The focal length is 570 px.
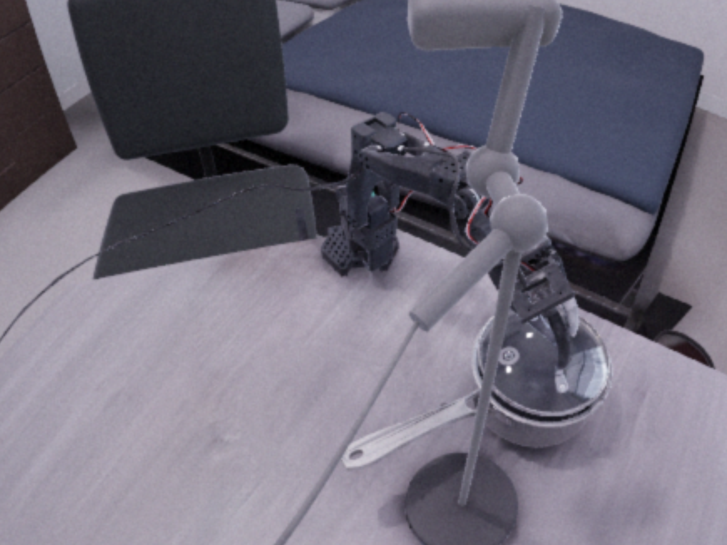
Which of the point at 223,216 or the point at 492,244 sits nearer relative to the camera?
the point at 492,244

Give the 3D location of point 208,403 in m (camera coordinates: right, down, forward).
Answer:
(-0.193, 0.157, 0.664)

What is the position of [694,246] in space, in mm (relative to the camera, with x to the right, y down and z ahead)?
(1180, -103, 1787)

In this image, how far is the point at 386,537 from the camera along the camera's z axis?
54.2cm

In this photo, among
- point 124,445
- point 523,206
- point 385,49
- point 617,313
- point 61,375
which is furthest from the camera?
point 385,49

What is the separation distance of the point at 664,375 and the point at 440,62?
1555 mm

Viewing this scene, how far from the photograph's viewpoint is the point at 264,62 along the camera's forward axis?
1.169 m

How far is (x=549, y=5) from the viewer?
0.803ft

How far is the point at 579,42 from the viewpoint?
204.5cm

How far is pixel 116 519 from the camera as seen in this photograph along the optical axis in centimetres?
56.7

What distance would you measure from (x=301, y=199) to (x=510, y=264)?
40.17 inches

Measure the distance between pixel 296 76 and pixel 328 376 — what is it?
149.5 centimetres

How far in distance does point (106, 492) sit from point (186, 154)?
1682 mm

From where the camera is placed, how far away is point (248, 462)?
24.02 inches

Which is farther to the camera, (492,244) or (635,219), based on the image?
(635,219)

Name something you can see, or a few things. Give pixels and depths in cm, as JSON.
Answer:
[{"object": "saucepan", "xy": [415, 428], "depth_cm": 52.0}]

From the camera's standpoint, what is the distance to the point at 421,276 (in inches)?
30.65

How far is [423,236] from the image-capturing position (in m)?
1.588
